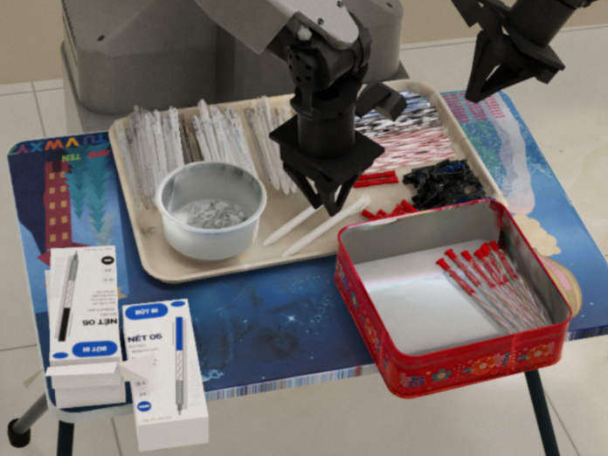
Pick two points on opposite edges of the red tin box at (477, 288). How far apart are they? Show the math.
Real span ≈ 20.3 cm
Edges: (352, 318), (547, 272)
Apparent span = √((547 − 352)² + (318 − 272)²) = 200 px
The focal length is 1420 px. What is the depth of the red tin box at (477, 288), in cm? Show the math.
Depth = focal length × real span ÷ apparent span = 1420 × 20.3 ÷ 200 = 144.1 cm
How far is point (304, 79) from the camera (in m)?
1.350
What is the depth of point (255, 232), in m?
1.486
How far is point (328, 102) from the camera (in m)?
1.394
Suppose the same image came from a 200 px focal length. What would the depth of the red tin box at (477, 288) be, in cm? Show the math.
Depth = focal length × real span ÷ apparent span = 200 × 20.3 ÷ 200 = 20.3 cm
